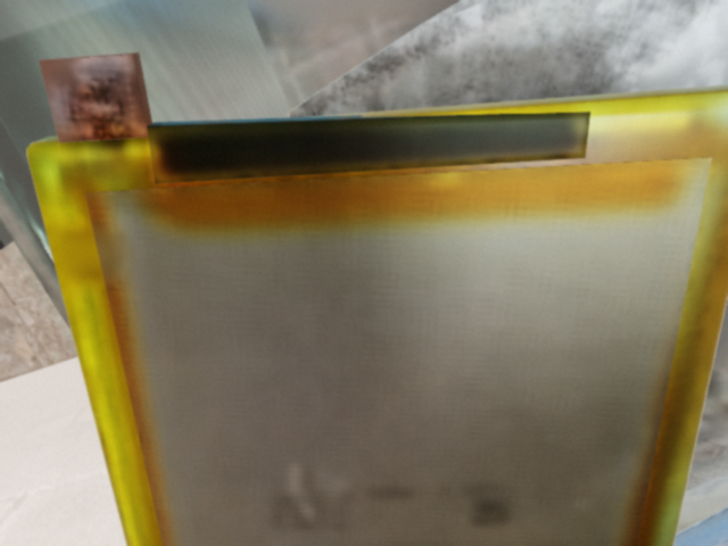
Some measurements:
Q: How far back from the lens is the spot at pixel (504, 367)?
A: 6.3 centimeters
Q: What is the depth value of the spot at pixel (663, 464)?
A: 6.7 centimeters
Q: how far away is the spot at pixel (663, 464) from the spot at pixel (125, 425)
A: 5.8 centimeters
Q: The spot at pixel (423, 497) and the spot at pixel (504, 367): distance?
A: 1.9 centimeters
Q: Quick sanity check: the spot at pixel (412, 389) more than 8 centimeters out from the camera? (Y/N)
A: N
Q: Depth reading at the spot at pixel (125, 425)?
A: 6.7 centimeters
